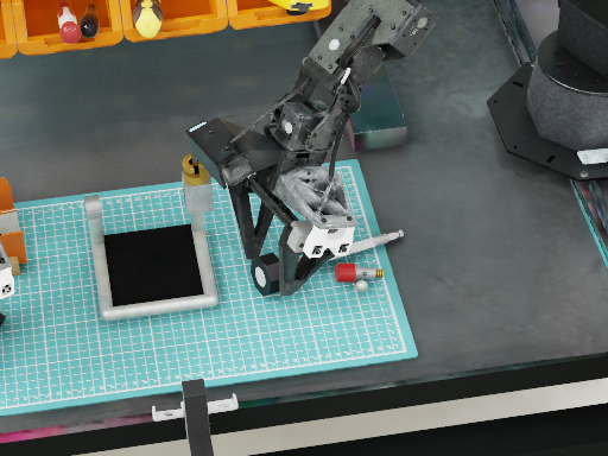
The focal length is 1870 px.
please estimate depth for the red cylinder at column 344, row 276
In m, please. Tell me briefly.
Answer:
Somewhere near 1.80 metres.
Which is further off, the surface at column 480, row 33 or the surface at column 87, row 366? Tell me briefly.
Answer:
The surface at column 480, row 33, by depth.
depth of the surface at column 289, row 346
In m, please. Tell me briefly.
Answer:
Its depth is about 1.75 metres.
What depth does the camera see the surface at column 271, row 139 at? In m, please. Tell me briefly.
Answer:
Looks like 1.71 metres.
